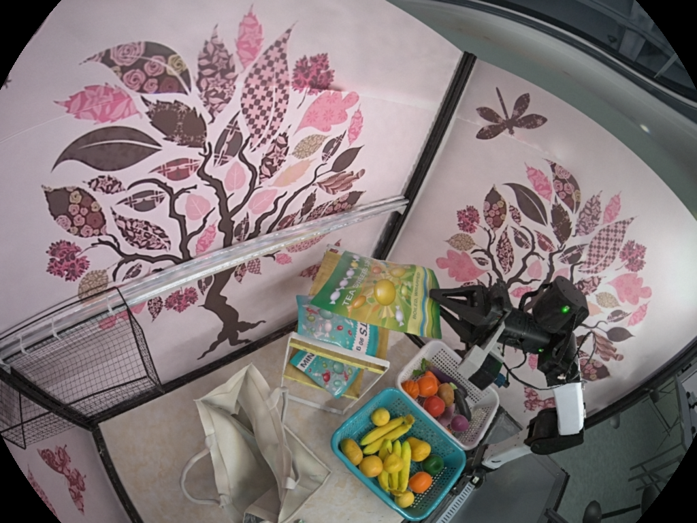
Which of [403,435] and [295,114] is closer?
[295,114]

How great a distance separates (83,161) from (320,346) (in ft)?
1.61

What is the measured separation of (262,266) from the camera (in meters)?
0.66

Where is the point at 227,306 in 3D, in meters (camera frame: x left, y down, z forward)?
(0.323, 0.119, 0.659)

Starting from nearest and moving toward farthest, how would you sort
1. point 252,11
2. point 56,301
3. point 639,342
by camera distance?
point 252,11 < point 56,301 < point 639,342

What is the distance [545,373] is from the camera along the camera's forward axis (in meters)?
0.30

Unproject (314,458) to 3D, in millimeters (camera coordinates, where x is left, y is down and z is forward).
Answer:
(92, 539, 591)

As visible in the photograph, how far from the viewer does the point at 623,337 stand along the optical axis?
44.4 centimetres

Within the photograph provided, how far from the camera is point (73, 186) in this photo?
213 mm

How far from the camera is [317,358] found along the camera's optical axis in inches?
24.88

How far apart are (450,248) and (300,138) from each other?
0.59 meters

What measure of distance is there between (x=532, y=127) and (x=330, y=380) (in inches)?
32.20

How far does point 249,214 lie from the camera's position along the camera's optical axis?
0.51 meters

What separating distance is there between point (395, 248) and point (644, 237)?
84.0 cm

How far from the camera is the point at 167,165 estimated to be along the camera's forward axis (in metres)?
0.31

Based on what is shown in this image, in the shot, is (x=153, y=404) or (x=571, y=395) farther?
(x=153, y=404)

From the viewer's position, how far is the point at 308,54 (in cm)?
33.1
